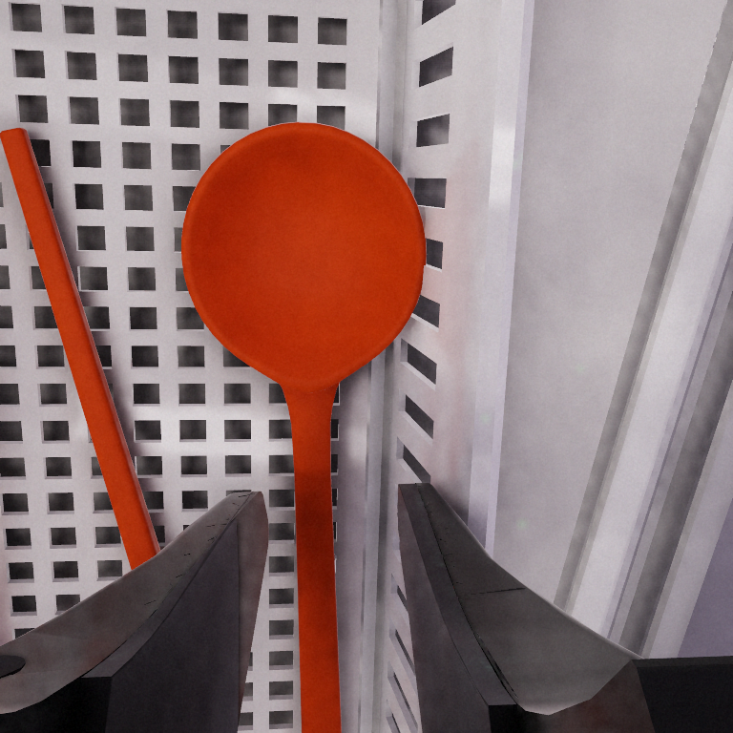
Q: Guess how far the surface at (374,494) is from the lens. Answer in a sentence.
A: I'd say 170 millimeters.
Q: Now find how far the orange spoon at pixel (274,229) is from the surface at (687,150). Tell me briefly.
A: About 98 millimeters apart.
Q: Please tell me whether the orange spoon at pixel (274,229) or the surface at (687,150) is farther from the camera. Answer in a sentence.
A: I think the surface at (687,150).
Q: Checking: how far is the surface at (100,309) from my camera right now? Tell me briefly.
A: Roughly 159 millimeters from the viewpoint.
Q: Based on this photo, what's the distance between the surface at (608,567) and the orange chopstick at pixel (101,414)? Tell me briefly.
A: approx 124 millimeters
Q: What is the distance between the surface at (540,116) and the surface at (374,494), measured point to point? Answer in a sentence.
A: They're about 82 millimeters apart.
Q: I'm checking: the orange chopstick at pixel (101,414) further than 380 millimeters from the camera? Yes or no?
A: No
Q: Estimate the camera's range to the surface at (123,215). Tell me briefly.
A: Somewhere near 148 millimeters.
